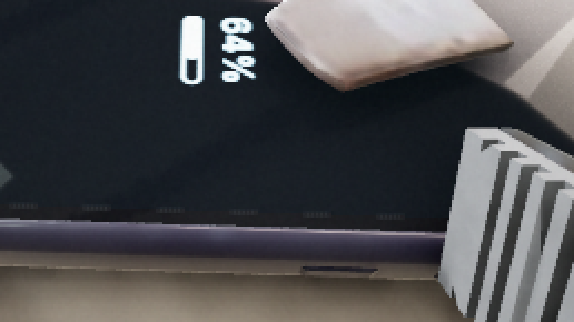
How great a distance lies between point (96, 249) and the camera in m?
0.073

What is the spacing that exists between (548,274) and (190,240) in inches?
1.69

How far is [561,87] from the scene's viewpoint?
0.106 m

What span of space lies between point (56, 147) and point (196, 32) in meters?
0.037

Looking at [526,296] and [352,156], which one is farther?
[352,156]

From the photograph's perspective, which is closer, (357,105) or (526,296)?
(526,296)

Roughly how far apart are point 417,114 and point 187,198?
4.4 centimetres

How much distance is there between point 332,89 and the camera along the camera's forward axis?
96 millimetres

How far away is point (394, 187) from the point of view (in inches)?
3.45

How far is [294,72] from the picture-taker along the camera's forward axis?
97mm

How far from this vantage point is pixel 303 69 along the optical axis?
0.098 m

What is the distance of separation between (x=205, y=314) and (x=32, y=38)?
2.40 inches

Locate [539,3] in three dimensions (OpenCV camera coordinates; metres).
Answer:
(0.052, -0.034, 0.118)

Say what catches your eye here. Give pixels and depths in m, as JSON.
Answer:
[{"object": "small flat scrap", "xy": [379, 21], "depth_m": 0.096}]

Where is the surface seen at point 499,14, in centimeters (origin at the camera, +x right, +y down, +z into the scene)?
(4.3, -3.1, 11.5)

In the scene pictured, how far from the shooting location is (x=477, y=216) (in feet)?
0.239

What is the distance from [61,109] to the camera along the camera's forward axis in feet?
0.274
